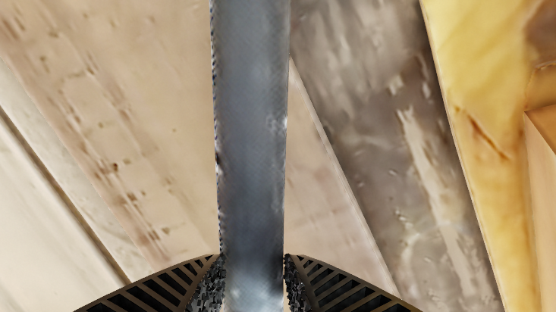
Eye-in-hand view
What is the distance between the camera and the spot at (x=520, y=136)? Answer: ~0.192 meters
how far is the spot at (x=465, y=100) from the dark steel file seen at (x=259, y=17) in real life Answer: ~0.107 meters
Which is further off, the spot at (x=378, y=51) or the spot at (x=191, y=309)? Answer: the spot at (x=378, y=51)
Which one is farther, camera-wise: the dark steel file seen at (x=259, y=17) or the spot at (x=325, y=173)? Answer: the spot at (x=325, y=173)
